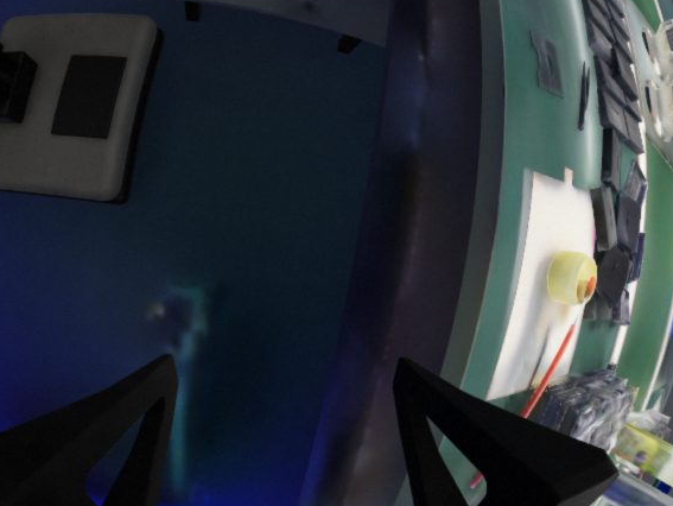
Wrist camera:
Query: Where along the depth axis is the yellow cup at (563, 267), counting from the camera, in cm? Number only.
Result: 31.8
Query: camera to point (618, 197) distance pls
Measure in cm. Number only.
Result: 38.5
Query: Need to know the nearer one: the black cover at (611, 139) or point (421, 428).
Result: point (421, 428)
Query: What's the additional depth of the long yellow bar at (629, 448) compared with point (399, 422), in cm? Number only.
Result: 25.5
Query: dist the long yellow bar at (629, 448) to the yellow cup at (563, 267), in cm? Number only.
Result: 39.2
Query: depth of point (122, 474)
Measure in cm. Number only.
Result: 7.2
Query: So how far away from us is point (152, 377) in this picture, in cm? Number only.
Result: 8.3
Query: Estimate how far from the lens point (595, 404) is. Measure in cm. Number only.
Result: 31.0
